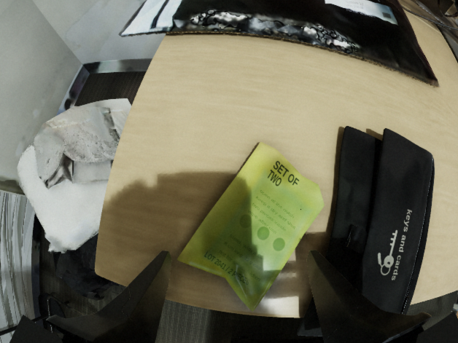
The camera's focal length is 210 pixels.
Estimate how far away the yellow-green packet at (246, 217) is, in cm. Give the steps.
True span: about 5.9 cm
Endpoints: (219, 199), (293, 250)
Span in the image = sqrt((293 - 219)^2 + (250 - 199)^2) = 90 px
Depth = focal length * true span / span in the image = 210 * 5.9 / 90 = 13.8 cm
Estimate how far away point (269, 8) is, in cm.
16.1
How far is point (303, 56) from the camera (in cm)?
16.9
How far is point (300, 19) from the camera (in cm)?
16.5
